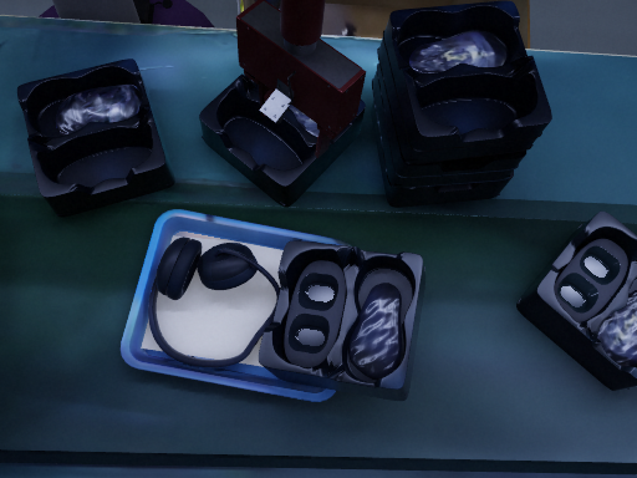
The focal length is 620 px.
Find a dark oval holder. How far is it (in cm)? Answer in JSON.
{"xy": [311, 294], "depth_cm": 93.7}
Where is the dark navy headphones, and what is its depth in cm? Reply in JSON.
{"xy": [177, 273], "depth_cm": 90.6}
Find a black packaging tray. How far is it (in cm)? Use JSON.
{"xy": [397, 387], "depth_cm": 80.9}
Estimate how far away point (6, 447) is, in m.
0.884
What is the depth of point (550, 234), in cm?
106.0
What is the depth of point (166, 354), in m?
0.941
